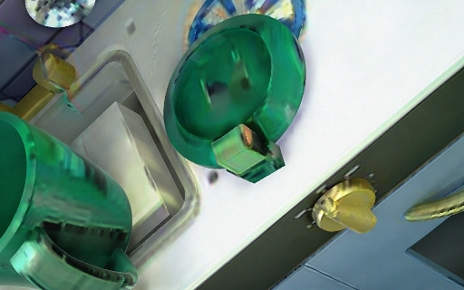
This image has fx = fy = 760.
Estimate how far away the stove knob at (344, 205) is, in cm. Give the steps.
Real size ≈ 2.9 cm
Edges: (344, 181), (344, 228)
Size in pixels = 228 − 181 = 47 px
Distance from the camera = focal length × real size / size in pixels = 760 × 2.9 / 47 = 46.9 cm
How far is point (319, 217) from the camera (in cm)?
43.9
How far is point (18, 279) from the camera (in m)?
0.435
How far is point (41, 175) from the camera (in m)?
0.416
